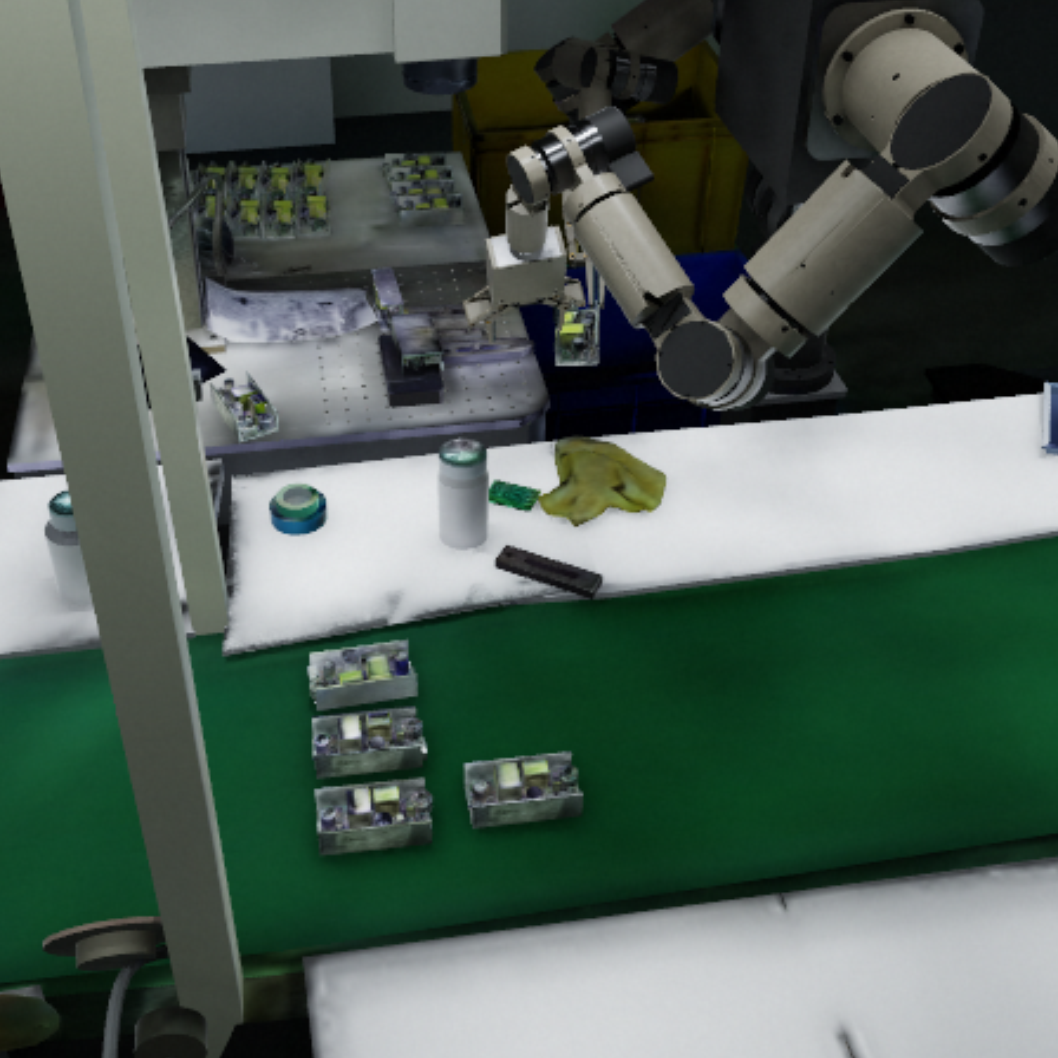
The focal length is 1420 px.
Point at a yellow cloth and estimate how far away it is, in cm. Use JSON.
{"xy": [589, 490], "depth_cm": 163.9}
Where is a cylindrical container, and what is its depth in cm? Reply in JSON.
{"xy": [456, 501], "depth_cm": 152.5}
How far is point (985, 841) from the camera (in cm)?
124.7
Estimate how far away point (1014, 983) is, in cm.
112.5
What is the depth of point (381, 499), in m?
1.643
